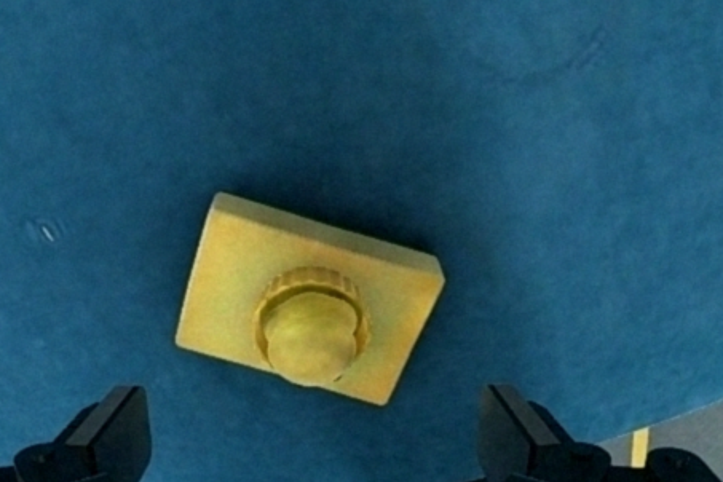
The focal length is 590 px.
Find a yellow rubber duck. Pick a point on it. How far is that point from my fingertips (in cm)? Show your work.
Where the fingertips would meet: at (313, 413), depth ≈ 15.1 cm
Yellow rubber duck: at (323, 337), depth ≈ 20.6 cm
Forward = object depth - fingertip depth = 20.6 - 15.1 = 5.5 cm
Right of the fingertips ≈ 0.4 cm
Down from the fingertips ≈ -1.4 cm
Total distance = √(forward² + right² + down²) = √(5.5² + 0.4² + (-1.4)²) = 5.7 cm
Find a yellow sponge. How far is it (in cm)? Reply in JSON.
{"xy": [396, 310], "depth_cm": 23.8}
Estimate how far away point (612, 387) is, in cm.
29.2
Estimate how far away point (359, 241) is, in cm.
23.5
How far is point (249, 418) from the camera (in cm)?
30.4
